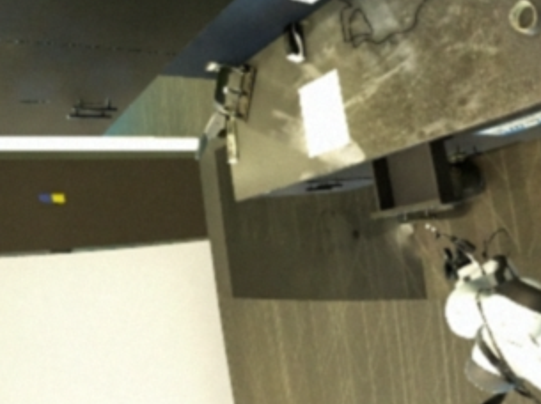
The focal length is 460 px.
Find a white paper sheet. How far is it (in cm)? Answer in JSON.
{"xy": [316, 123], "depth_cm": 176.6}
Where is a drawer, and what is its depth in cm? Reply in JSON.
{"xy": [424, 179], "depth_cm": 154.0}
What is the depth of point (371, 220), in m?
2.670
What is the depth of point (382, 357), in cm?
255.0
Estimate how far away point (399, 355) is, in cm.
244.1
